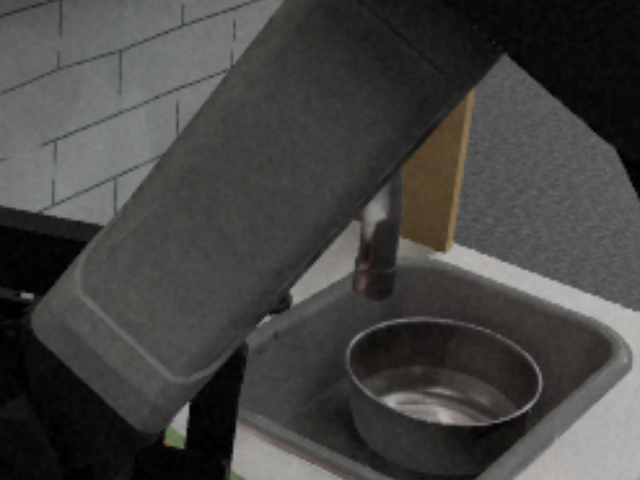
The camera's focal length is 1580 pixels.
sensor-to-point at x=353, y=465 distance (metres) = 0.826
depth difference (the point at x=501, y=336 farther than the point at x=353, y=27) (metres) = 0.602
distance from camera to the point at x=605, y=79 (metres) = 0.384
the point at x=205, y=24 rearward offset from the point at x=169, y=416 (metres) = 0.390
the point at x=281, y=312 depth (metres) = 0.971
